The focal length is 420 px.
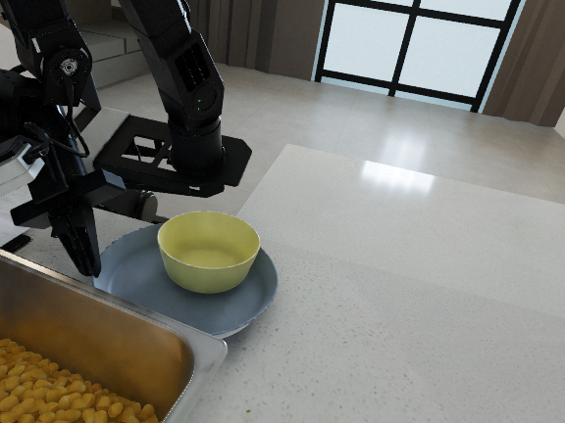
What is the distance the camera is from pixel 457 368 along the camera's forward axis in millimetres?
450

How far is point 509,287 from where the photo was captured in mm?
591

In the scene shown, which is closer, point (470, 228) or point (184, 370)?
point (184, 370)

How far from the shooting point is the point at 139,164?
0.682 metres

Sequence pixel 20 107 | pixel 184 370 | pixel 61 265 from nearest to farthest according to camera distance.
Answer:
pixel 184 370
pixel 20 107
pixel 61 265

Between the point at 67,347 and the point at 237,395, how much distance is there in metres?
0.153

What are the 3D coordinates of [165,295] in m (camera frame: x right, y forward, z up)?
(-0.129, 0.463, -0.092)

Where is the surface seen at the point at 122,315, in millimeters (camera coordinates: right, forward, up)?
(-123, 320, -80)

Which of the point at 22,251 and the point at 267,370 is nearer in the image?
the point at 267,370

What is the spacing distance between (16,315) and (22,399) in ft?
0.237

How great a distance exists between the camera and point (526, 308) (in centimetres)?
55.5

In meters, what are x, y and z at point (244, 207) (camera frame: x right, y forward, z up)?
(-0.061, 0.675, 0.007)

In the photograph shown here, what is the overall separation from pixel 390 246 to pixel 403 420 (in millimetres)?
291

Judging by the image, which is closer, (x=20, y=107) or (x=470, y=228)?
(x=20, y=107)

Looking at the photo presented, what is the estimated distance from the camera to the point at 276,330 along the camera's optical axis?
0.457m

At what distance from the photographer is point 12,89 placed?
40.2 centimetres

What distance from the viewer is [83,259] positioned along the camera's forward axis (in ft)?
1.434

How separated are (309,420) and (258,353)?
0.082 meters

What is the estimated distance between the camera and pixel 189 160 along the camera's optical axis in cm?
65.2

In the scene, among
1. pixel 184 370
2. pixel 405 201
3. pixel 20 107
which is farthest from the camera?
pixel 405 201

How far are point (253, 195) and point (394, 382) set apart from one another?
38.6cm

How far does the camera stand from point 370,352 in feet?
1.476

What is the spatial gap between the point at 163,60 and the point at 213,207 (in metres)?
1.803
